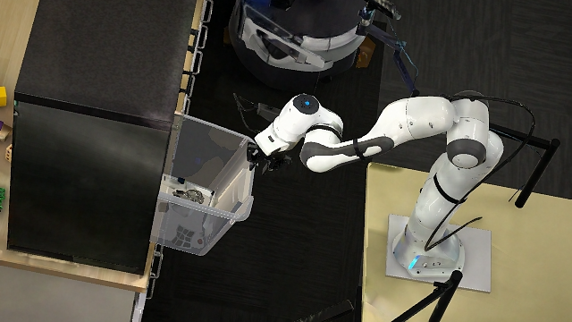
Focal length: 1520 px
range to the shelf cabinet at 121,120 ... 3.8m
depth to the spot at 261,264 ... 5.5m
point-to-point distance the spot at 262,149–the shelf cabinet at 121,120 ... 0.5m
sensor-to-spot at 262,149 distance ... 4.2m
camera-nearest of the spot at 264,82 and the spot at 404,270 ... the spot at 404,270
